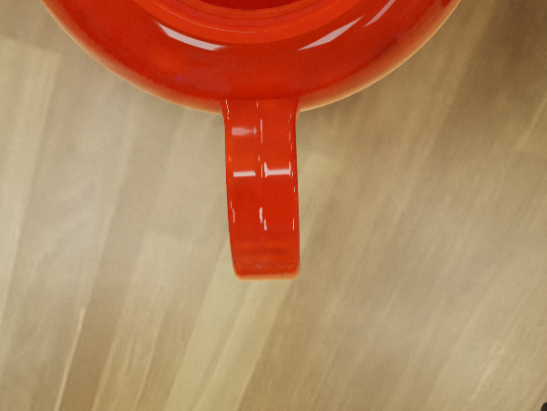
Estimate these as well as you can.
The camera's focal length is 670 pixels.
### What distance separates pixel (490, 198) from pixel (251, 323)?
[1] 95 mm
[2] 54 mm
[1]

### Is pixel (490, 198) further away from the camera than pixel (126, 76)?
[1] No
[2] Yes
[2]

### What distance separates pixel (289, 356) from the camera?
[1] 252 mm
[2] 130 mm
[1]

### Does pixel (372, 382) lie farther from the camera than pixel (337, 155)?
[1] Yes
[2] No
[1]

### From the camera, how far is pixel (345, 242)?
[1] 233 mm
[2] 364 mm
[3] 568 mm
[1]

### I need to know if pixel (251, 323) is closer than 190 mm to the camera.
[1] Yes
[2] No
[2]

